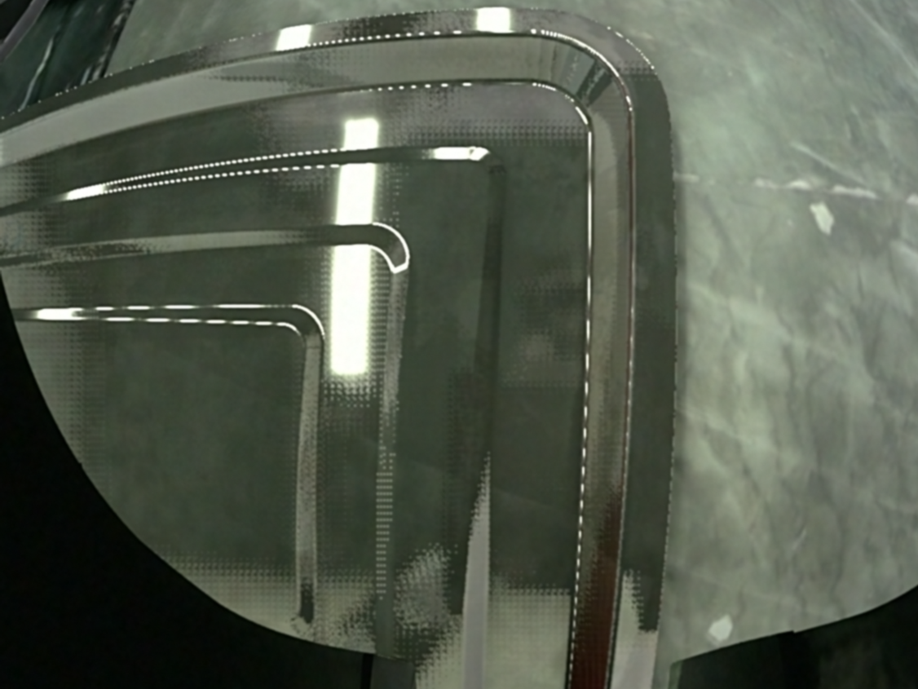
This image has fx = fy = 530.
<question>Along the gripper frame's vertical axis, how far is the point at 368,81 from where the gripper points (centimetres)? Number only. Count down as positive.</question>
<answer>-12.6</answer>
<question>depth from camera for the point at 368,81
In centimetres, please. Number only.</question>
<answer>13.4</answer>
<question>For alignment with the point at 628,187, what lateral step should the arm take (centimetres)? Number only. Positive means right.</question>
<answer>1.9</answer>
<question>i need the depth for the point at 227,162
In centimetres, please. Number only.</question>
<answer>13.6</answer>
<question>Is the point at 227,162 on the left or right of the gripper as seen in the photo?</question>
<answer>left</answer>
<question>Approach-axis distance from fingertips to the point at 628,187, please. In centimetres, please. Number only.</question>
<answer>4.3</answer>
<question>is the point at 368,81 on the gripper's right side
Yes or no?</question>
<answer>no</answer>
